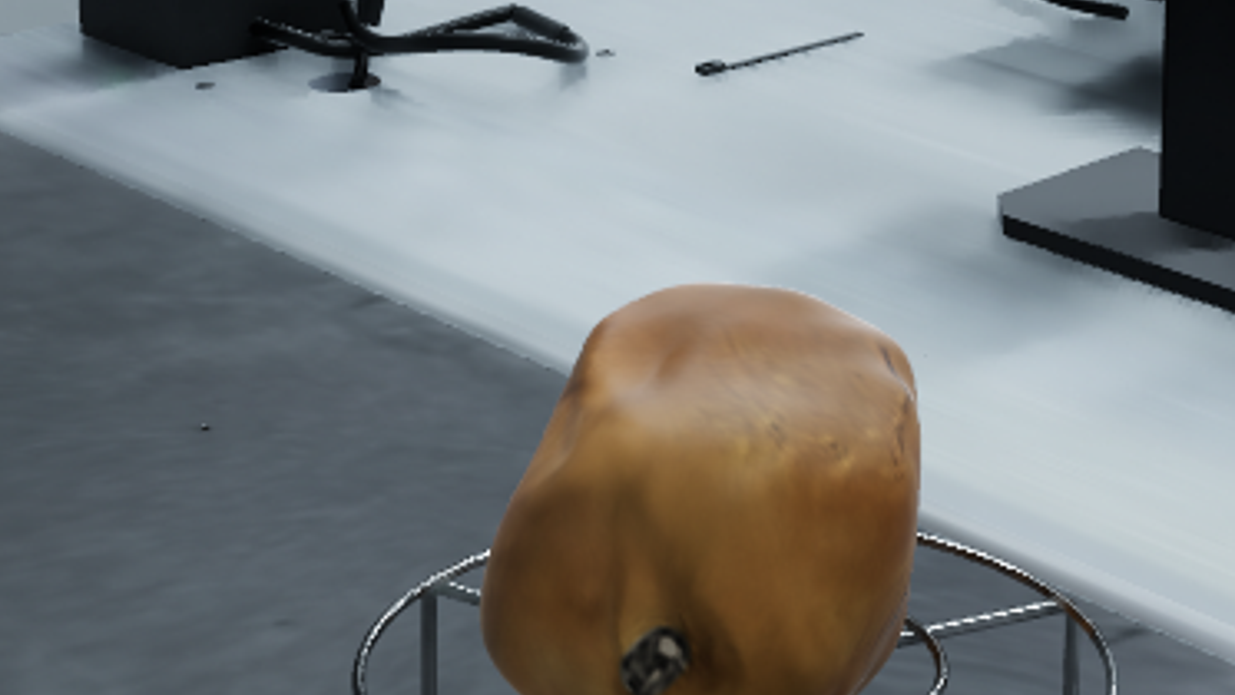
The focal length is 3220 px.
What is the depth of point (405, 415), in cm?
63.6
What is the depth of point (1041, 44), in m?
0.877
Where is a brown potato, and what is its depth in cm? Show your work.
Position in the image: (630, 544)
Opposite edges: (539, 446), (905, 618)
Apparent size = √((905 − 539)² + (618 − 446)²) = 404 px
Real size ≈ 5.5 cm
Distance from the camera = focal length × real size ÷ apparent size = 3220 × 5.5 ÷ 404 = 43.8 cm
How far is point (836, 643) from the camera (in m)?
0.422
